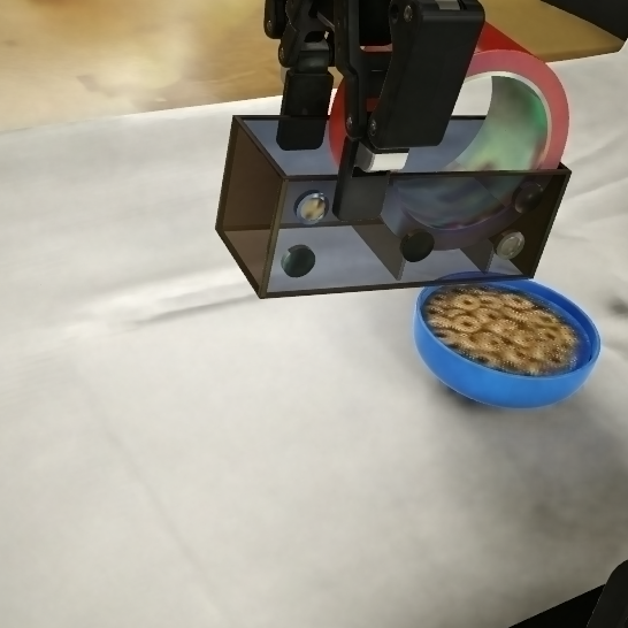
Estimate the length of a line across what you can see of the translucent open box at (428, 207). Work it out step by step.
Actual size ≈ 15.8 cm
Opposite edges: (218, 207), (558, 207)
Size in the image = 558 - 218 = 340 px
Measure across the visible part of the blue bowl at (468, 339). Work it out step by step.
Actual size ≈ 10.2 cm
Opposite edges: (415, 343), (600, 343)
Size in the image = 600 - 415 = 185 px
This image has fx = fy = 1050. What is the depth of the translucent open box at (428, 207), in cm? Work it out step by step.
Depth = focal length × actual size / size in the image = 1050 × 15.8 / 340 = 48.8 cm
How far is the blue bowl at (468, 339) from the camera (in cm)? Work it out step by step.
Depth = focal length × actual size / size in the image = 1050 × 10.2 / 185 = 57.9 cm
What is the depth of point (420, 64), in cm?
37.3
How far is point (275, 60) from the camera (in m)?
0.943
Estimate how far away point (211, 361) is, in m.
0.570
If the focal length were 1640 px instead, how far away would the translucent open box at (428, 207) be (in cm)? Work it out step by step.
Depth = focal length × actual size / size in the image = 1640 × 15.8 / 340 = 76.2 cm
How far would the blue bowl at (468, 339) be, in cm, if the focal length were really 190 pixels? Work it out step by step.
Depth = focal length × actual size / size in the image = 190 × 10.2 / 185 = 10.5 cm
